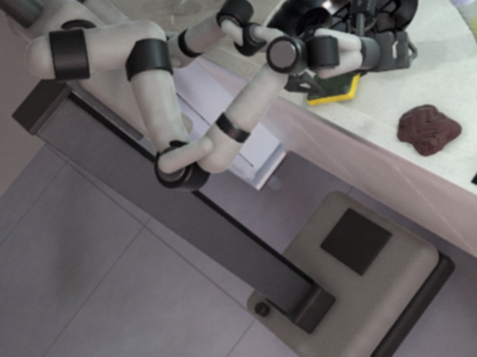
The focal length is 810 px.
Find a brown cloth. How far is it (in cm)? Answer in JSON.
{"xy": [442, 128], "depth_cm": 155.1}
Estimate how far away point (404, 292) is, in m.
2.216
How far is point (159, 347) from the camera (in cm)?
288.0
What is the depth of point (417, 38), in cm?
175.7
